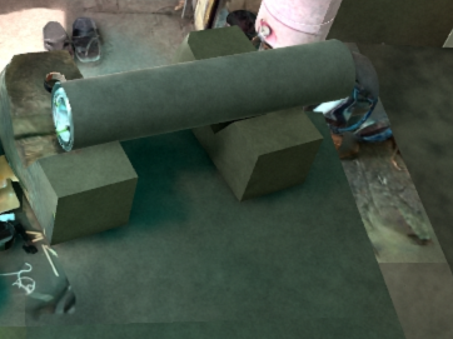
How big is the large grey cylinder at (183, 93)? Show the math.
Physical span: about 63.1 cm
Opposite edges: (52, 118), (354, 62)
Span in pixels = sqrt((354 - 52)^2 + (118 - 62)^2) = 307 px
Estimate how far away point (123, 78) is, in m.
1.547
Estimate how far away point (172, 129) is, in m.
1.591
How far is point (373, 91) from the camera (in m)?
2.931
